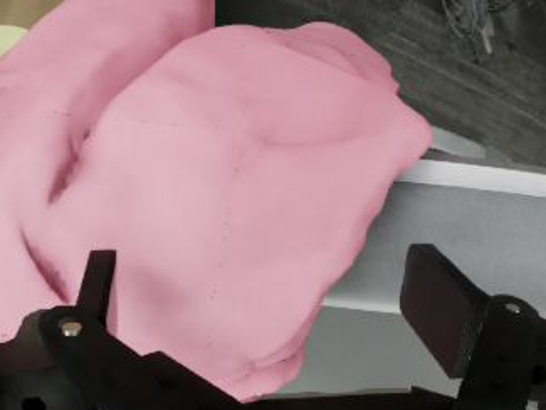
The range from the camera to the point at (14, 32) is 11.9 in.
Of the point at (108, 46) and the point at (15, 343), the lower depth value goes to the point at (15, 343).
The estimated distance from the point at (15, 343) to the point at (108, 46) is 4.8 in.
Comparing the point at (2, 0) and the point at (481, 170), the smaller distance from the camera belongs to the point at (481, 170).
